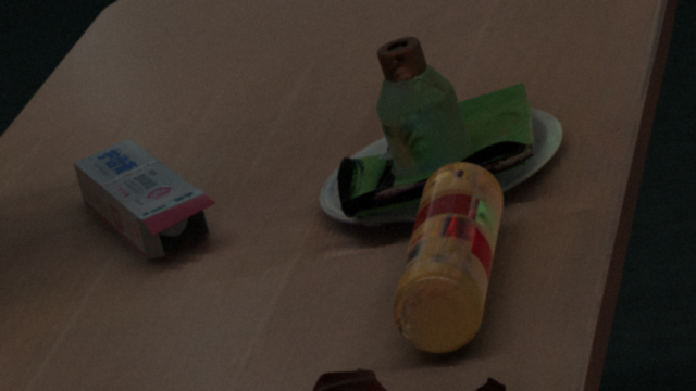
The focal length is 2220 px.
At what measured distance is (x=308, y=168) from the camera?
191.6cm

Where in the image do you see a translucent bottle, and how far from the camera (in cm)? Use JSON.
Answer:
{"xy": [432, 141], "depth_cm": 175.5}

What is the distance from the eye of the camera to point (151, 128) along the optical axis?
84.30 inches

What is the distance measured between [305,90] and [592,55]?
0.299 m

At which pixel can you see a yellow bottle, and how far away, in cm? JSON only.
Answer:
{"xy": [464, 260], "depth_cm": 152.3}

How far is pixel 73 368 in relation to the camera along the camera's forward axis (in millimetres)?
1691

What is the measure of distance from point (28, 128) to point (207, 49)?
0.205 meters

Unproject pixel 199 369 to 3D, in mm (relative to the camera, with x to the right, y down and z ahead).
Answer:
(-109, 128, 1619)

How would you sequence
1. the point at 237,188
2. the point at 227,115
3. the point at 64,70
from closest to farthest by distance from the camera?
the point at 237,188, the point at 227,115, the point at 64,70

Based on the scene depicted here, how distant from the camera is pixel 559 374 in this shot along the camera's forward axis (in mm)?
1444

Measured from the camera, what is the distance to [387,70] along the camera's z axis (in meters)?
1.752

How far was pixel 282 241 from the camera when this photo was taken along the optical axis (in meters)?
1.788

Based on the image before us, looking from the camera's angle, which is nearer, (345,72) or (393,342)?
(393,342)

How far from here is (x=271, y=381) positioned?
156.5cm

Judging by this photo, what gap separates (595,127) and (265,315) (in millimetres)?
328

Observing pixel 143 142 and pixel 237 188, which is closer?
pixel 237 188

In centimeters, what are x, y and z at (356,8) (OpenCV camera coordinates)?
(0.8, -19.3, 228.5)

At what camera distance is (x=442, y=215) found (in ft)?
5.178

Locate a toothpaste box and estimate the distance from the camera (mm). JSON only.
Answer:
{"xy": [138, 198], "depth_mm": 1859}

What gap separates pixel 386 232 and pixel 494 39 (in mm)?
387
